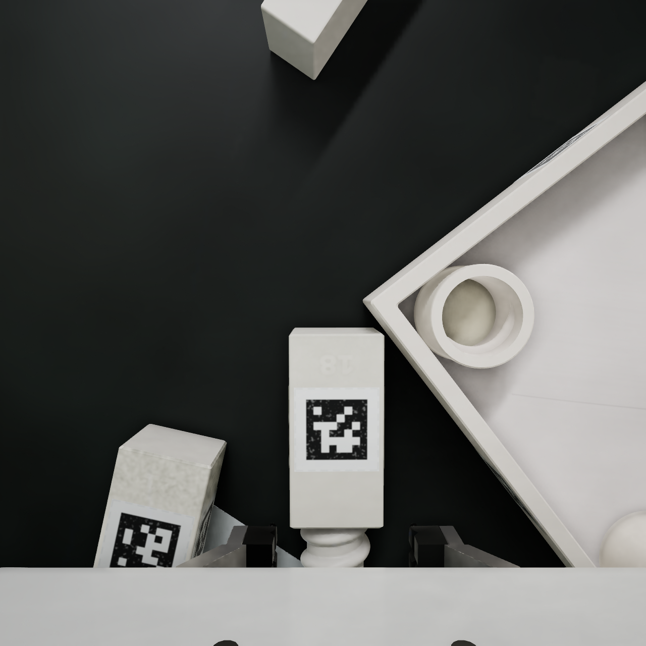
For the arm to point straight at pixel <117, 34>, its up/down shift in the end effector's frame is 0.18 metres up.
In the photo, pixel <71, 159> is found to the left of the gripper.
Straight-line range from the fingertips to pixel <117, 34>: 0.20 metres.
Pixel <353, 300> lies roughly 0.09 metres from the fingertips.
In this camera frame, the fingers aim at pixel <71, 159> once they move up.
